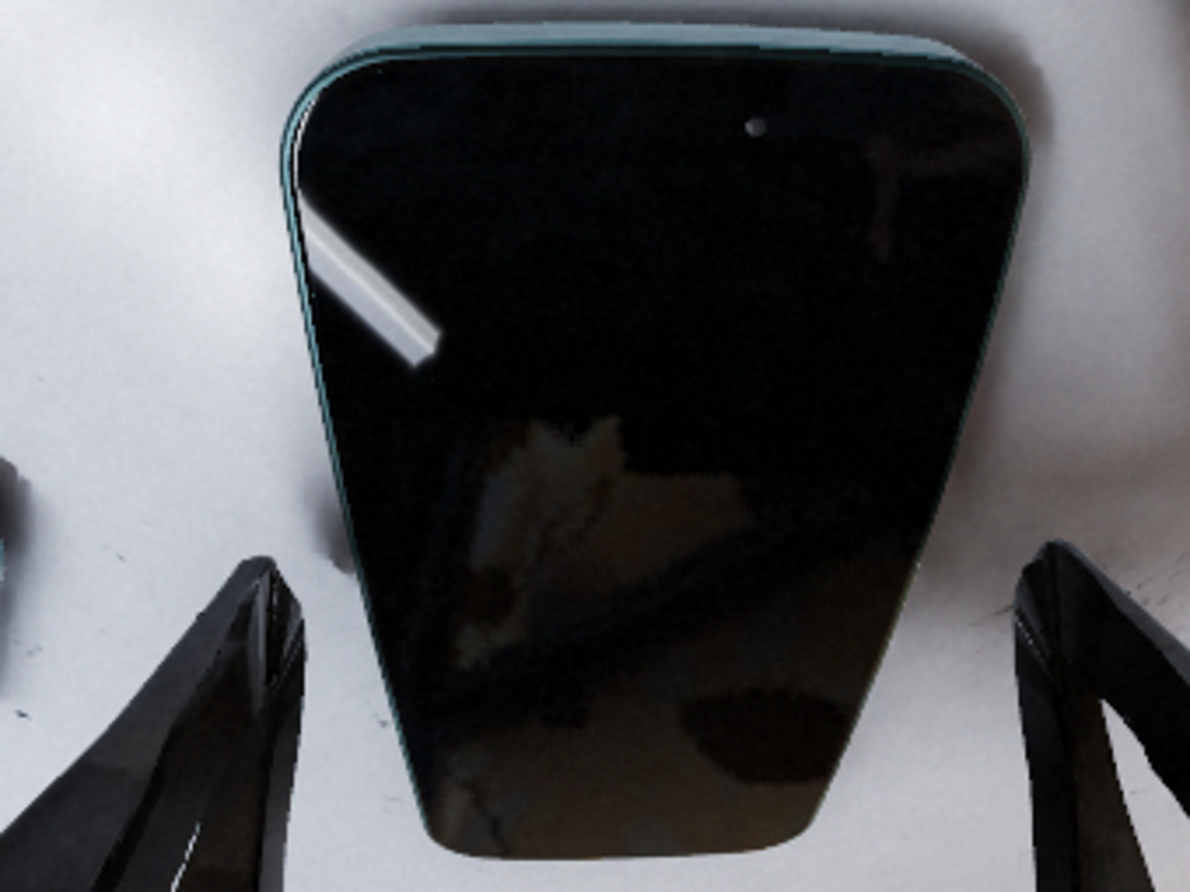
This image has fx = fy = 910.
### Estimate the black phone near (x=621, y=487)'s real width, not how big it looks in the image.
roughly 7.0 cm

### depth of the black phone near (x=621, y=487)
roughly 9.9 cm

